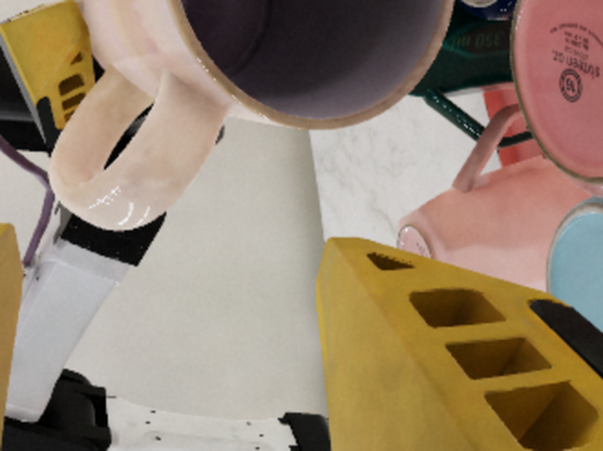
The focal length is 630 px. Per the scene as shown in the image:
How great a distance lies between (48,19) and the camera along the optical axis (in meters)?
0.199

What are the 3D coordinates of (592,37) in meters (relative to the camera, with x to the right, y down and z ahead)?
(0.092, -0.053, 0.175)

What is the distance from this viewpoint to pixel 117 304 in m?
0.881

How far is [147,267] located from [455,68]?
25.60 inches

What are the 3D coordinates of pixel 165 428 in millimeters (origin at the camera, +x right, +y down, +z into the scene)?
(-117, 189, 549)

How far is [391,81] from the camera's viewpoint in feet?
0.541

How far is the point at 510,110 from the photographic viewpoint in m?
0.334

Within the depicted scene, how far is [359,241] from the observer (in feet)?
0.315

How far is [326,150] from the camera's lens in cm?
81.3

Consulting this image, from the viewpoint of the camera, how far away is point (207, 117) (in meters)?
0.153

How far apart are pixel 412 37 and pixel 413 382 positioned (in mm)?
126

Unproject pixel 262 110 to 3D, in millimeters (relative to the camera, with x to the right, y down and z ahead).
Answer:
(-9, -26, 139)

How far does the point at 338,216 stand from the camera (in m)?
0.818

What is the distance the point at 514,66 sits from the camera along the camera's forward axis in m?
0.213
